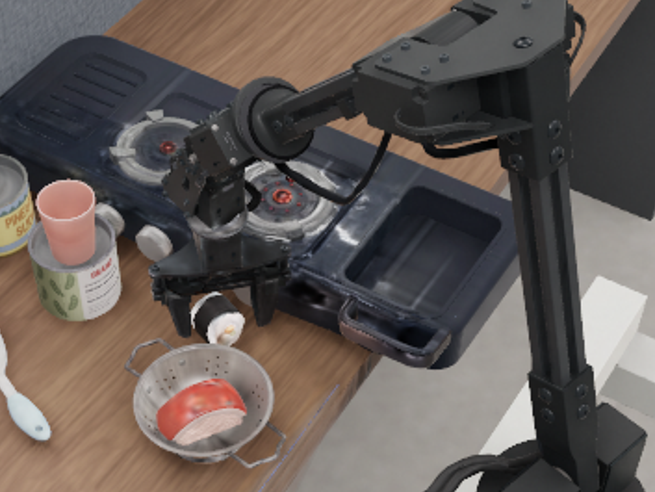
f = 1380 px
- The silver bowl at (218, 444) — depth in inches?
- 37.3 inches
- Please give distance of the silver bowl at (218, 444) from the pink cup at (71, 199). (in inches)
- 8.5 inches
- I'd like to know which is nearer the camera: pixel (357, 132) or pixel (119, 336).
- Pixel (119, 336)
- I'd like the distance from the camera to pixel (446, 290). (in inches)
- 41.4 inches
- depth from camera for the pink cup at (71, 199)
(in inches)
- 39.8 inches
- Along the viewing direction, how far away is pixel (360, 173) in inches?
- 42.9 inches
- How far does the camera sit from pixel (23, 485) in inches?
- 36.6 inches
